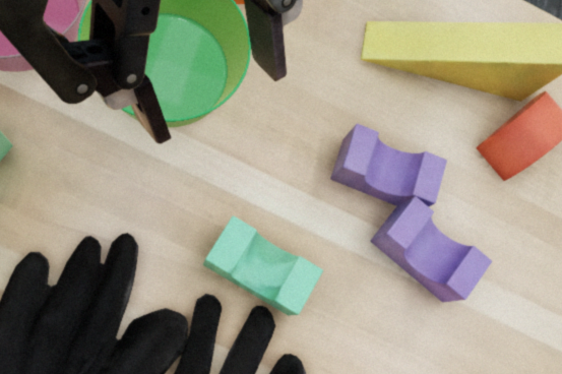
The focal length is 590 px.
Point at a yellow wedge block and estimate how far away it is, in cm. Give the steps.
Position in the image: (524, 48)
Endpoints: (469, 88), (470, 22)
Span in pixels = sqrt((470 - 469)^2 + (88 - 22)^2) = 66 px
Real span: about 5.6 cm
Depth = focal length * real span / span in pixels = 590 * 5.6 / 66 = 50.1 cm
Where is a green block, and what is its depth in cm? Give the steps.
Position in the image: (293, 281)
Endpoints: (217, 240), (309, 295)
Span in pixels = sqrt((309 - 217)^2 + (295 - 240)^2) = 107 px
Real span: about 7.4 cm
Depth = focal length * real span / span in pixels = 590 * 7.4 / 107 = 40.8 cm
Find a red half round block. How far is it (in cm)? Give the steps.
Position in the image: (540, 138)
Endpoints: (492, 167), (560, 108)
Span in pixels = sqrt((560 - 492)^2 + (167 - 108)^2) = 90 px
Real span: about 7.2 cm
Depth = focal length * real span / span in pixels = 590 * 7.2 / 90 = 47.2 cm
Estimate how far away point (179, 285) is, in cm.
43.1
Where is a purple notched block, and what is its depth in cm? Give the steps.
Position in the image: (390, 165)
Endpoints: (339, 149), (438, 189)
Span in pixels = sqrt((438 - 339)^2 + (189 - 149)^2) = 107 px
Real span: about 8.1 cm
Depth = focal length * real span / span in pixels = 590 * 8.1 / 107 = 44.7 cm
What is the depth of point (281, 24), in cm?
25.5
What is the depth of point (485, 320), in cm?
47.0
